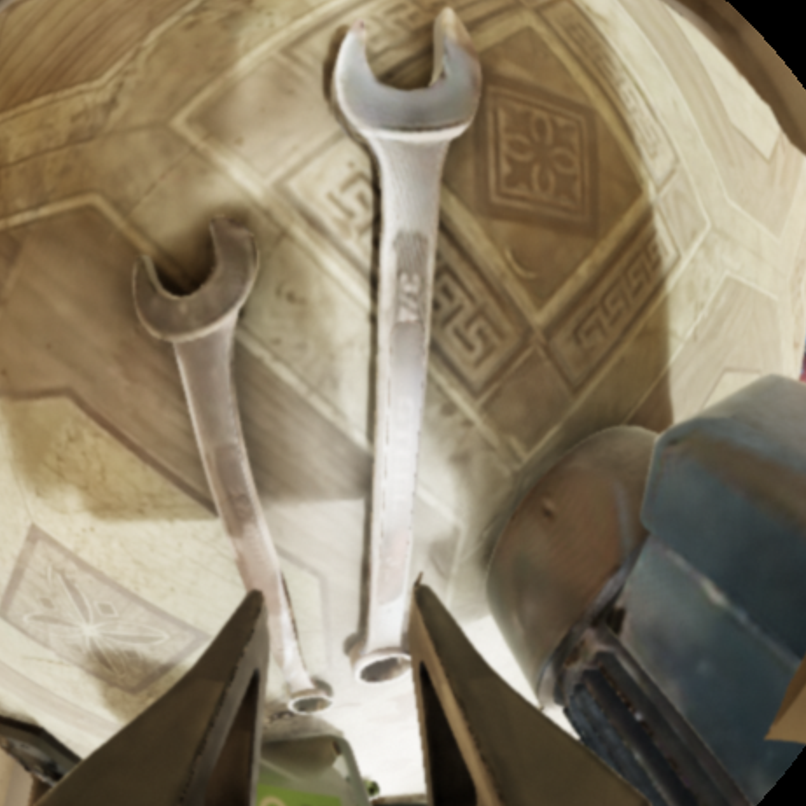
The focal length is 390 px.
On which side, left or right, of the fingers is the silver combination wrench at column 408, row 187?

right

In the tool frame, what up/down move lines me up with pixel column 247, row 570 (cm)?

1.2 cm down

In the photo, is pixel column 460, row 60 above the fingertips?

yes

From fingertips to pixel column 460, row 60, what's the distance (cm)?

14.8 cm

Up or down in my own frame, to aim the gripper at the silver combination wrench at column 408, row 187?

up

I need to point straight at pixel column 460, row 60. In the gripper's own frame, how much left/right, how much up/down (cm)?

3.2 cm right and 13.8 cm up

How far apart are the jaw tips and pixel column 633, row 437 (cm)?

11.8 cm

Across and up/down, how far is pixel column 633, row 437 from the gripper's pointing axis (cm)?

10.8 cm right and 2.6 cm up

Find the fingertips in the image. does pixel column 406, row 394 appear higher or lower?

higher

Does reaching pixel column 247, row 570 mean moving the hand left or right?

left

